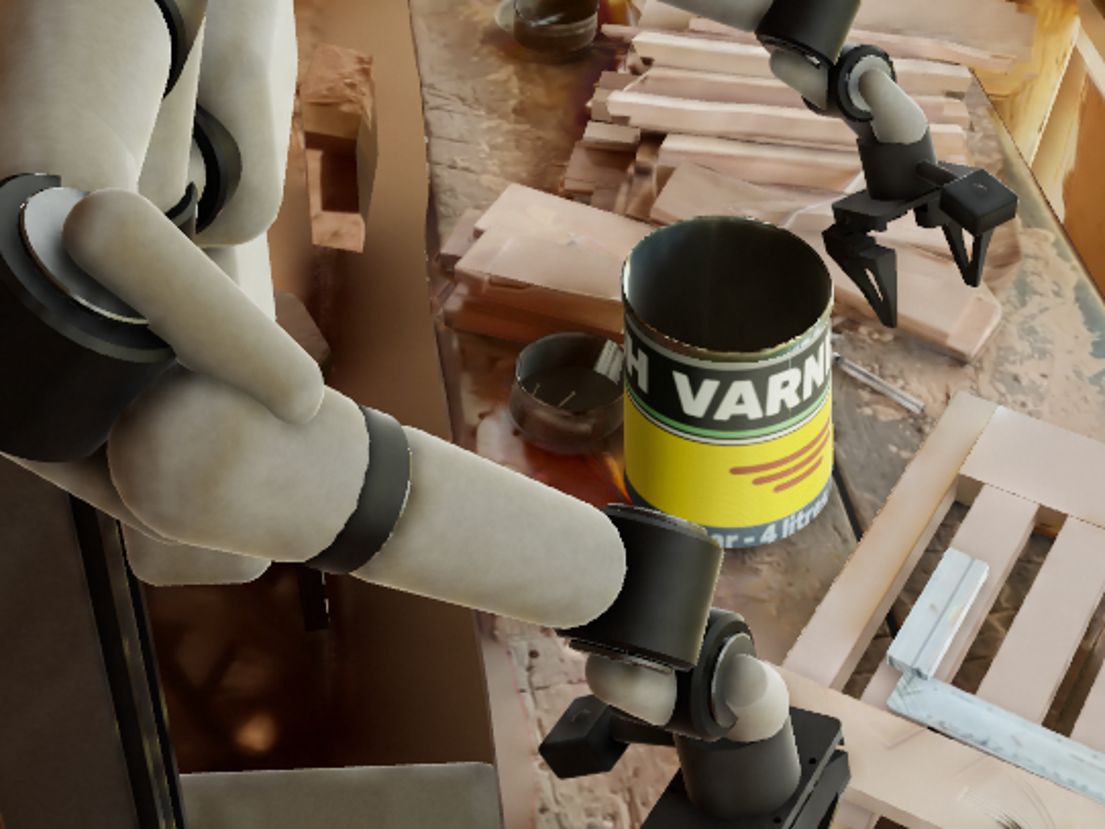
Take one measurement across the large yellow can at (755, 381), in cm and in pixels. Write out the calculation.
True size: about 15.3 cm
Opposite edges: (624, 381), (831, 381)
Size in the image = 831 - 624 = 207 px
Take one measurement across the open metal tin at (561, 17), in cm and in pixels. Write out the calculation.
True size: about 8.7 cm
Opposite edges: (514, 17), (596, 17)
Size in the image = 596 - 514 = 82 px
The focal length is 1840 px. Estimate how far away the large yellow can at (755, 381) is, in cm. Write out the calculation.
Depth = focal length * true size / size in the image = 1840 * 15.3 / 207 = 136.0 cm
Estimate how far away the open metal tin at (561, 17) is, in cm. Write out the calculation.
Depth = focal length * true size / size in the image = 1840 * 8.7 / 82 = 195.2 cm
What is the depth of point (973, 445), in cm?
144.6
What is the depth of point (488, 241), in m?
1.60
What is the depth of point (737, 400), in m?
1.31
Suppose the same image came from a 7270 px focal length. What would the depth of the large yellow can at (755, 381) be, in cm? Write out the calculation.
Depth = focal length * true size / size in the image = 7270 * 15.3 / 207 = 537.3 cm
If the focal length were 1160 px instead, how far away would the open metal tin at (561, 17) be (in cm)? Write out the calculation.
Depth = focal length * true size / size in the image = 1160 * 8.7 / 82 = 123.1 cm
